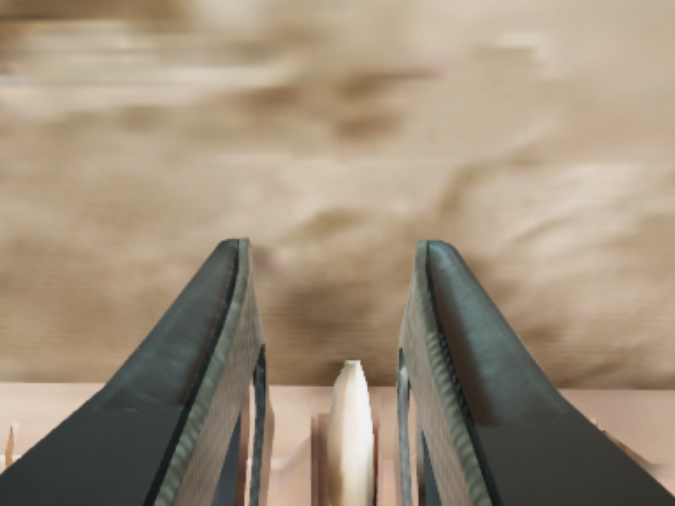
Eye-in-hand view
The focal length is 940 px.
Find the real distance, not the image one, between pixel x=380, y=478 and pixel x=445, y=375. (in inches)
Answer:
~2.4 inches
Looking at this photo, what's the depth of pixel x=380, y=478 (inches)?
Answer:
~5.3 inches
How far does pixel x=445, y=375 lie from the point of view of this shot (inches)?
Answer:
~3.0 inches
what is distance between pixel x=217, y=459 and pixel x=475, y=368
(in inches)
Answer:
~0.9 inches
